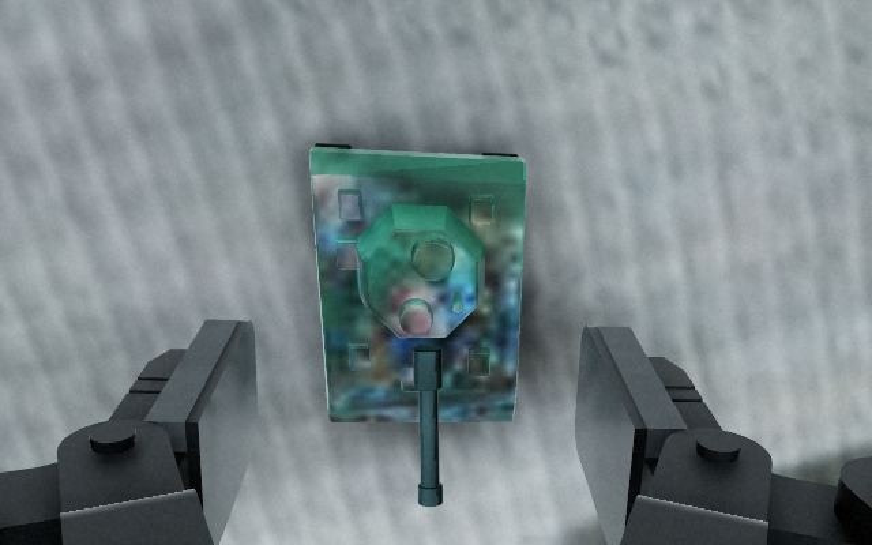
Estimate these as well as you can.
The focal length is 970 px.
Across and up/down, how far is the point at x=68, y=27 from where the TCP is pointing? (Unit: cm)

5.9 centimeters left; 5.3 centimeters up

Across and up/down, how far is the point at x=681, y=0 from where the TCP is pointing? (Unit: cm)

4.4 centimeters right; 5.7 centimeters up

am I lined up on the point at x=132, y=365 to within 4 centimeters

no

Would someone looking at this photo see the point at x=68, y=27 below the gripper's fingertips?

no

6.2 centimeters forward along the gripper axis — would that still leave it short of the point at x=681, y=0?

no

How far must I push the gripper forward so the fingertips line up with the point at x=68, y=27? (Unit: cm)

approx. 3.0 centimeters

